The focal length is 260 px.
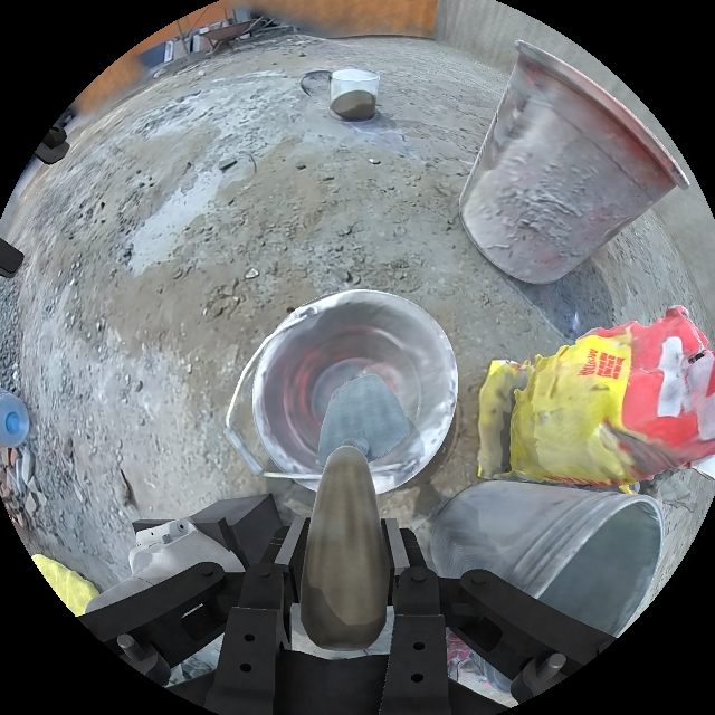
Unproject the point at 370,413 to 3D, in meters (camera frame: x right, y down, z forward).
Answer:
(0.012, 0.054, 0.249)

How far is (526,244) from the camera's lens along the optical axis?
47.4 cm

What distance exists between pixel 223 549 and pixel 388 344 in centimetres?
43.5

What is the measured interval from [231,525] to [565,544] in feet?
1.404

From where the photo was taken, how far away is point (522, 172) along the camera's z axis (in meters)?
0.351

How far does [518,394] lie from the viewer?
0.380m

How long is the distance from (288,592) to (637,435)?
0.320 meters

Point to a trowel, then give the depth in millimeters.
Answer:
(351, 503), 99 millimeters

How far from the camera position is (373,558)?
2.95 inches

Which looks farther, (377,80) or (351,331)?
(377,80)

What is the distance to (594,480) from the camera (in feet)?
0.779

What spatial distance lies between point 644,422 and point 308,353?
1.635 feet

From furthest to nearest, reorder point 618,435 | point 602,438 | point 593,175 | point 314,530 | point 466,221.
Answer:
point 466,221
point 593,175
point 602,438
point 618,435
point 314,530

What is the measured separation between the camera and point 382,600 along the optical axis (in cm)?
6.0

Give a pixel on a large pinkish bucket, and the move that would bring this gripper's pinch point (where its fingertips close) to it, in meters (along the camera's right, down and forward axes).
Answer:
(530, 200), offset (0.350, -0.395, 0.285)

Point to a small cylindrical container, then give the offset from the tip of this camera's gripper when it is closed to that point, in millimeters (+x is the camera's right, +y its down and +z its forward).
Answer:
[361,102], offset (21, -1117, 617)

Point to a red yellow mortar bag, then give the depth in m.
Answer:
(639, 430), 0.150 m

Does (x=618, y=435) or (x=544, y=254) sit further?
(x=544, y=254)

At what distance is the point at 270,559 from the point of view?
73mm

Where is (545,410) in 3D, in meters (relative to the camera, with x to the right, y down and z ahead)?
(0.272, 0.077, 0.309)

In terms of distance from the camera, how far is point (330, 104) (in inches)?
29.85
